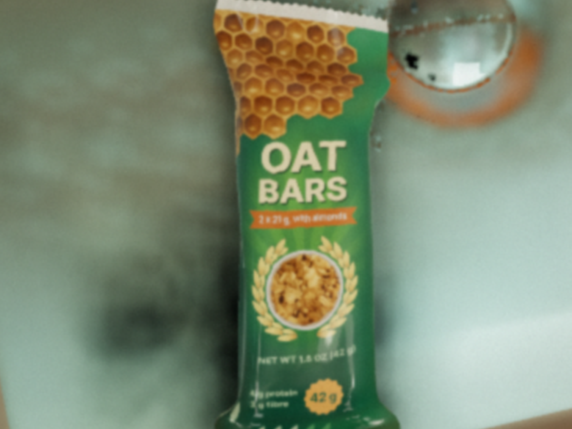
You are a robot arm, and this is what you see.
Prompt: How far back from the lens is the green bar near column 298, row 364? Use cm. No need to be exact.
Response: 27

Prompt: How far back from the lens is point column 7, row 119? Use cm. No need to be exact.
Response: 29

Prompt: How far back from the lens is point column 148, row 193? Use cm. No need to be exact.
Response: 29

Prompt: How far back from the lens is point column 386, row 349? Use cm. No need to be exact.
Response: 29

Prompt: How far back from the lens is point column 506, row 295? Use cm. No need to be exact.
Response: 29

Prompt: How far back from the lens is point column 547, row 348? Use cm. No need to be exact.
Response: 29

